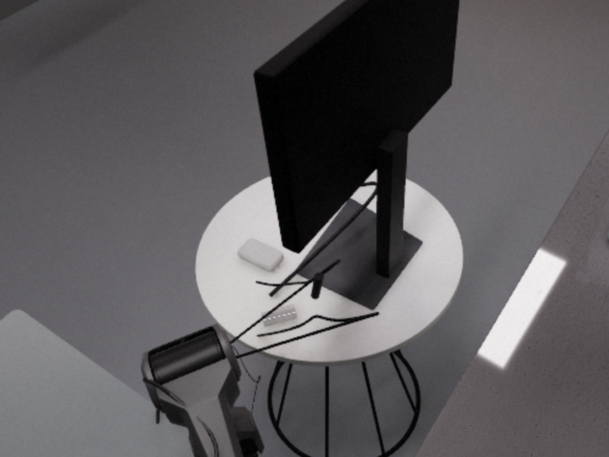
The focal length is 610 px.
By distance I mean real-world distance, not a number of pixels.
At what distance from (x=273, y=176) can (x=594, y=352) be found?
0.577 metres

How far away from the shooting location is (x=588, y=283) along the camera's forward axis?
1.071 m

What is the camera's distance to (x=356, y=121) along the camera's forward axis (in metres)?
0.960

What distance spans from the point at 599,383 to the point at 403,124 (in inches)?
20.87

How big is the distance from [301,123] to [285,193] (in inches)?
4.16

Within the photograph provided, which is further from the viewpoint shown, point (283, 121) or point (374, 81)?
point (374, 81)

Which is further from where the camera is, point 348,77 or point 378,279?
point 378,279

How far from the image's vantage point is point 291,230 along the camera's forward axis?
93.1 centimetres

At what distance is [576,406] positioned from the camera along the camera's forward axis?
0.915 m

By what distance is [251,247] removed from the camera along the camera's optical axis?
4.463 ft

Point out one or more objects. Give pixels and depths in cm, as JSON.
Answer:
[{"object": "light grey rounded block", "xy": [272, 258], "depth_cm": 133.1}]

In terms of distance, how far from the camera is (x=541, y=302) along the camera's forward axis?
3.447 feet

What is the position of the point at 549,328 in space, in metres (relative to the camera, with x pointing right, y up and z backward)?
(0.400, -0.163, -1.013)

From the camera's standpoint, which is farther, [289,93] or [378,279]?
[378,279]

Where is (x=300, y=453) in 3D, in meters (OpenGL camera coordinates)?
(-0.012, -0.634, -1.714)

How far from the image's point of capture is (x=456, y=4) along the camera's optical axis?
3.670 feet

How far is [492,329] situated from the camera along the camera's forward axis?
102.1 cm

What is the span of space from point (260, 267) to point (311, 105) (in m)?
0.576
